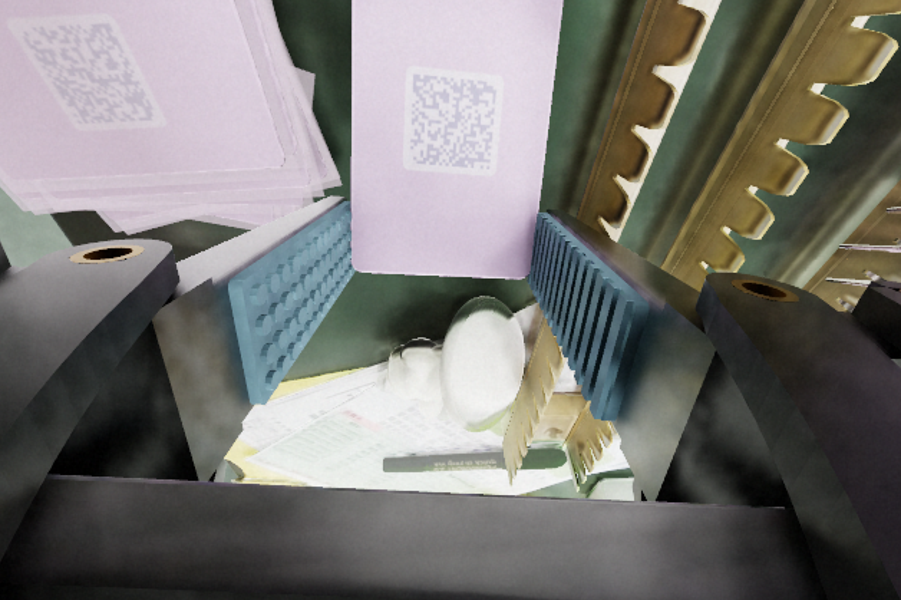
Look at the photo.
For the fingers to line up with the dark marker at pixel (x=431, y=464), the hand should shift 1.3 cm to the left.
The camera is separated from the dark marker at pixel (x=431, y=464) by 26.7 cm.
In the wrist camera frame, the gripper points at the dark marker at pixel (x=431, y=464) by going down.
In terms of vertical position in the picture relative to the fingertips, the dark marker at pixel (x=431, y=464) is further down.
